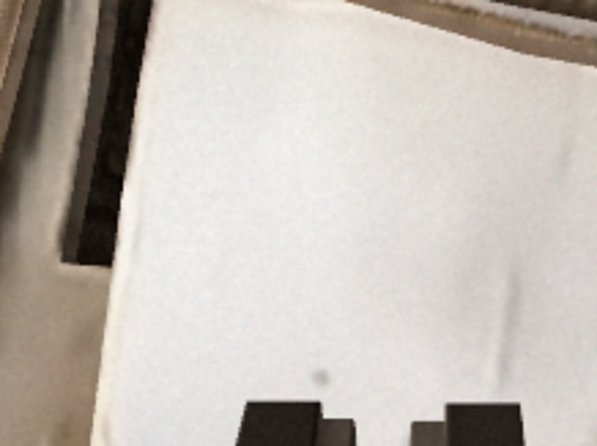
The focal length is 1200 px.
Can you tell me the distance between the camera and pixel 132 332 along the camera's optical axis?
0.24 m

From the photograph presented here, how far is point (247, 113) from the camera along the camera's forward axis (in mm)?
231

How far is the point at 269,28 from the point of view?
0.23 metres

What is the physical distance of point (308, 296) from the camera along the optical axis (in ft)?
0.73

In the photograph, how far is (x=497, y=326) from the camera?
0.21m

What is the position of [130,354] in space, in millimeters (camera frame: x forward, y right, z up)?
(237, -32, -25)

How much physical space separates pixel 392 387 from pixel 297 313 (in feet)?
0.07

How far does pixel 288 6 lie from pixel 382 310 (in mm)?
61

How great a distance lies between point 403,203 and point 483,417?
117 millimetres

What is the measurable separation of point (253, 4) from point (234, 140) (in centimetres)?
2.7

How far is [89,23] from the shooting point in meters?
0.24

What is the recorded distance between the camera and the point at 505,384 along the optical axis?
210mm

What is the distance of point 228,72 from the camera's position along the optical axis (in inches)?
9.18

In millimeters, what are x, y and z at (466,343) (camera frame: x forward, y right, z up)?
(213, 30, -22)

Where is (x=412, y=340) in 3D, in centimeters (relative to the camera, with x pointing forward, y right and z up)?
(21.7, 2.1, -2.1)

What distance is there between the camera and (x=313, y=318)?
22.3 centimetres

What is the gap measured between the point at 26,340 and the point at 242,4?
0.08 meters

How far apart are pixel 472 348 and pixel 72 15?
0.10 m
